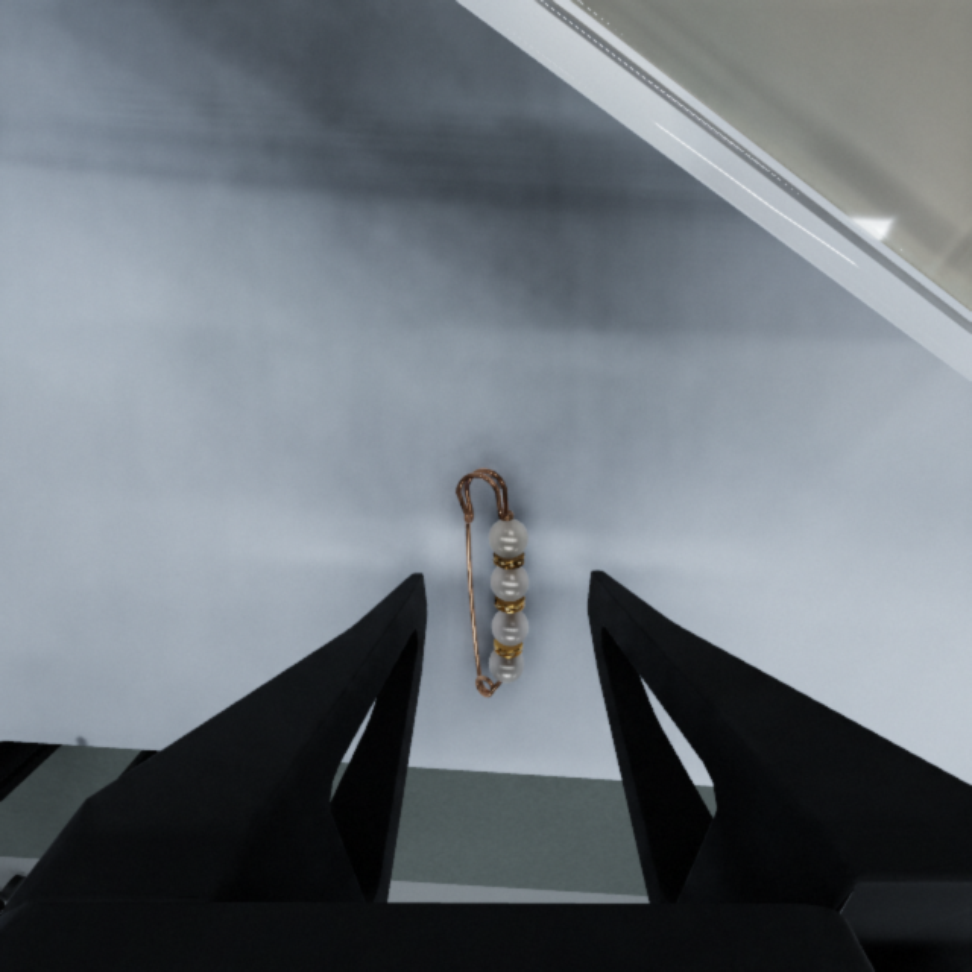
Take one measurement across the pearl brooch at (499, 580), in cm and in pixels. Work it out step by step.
Real size ≈ 1.9 cm
Opposite edges: (467, 584), (528, 577)
Size in the image = √((528 - 467)² + (584 - 577)²) = 61 px
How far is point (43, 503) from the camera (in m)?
0.12
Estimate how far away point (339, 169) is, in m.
0.09
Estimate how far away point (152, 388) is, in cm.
10.9
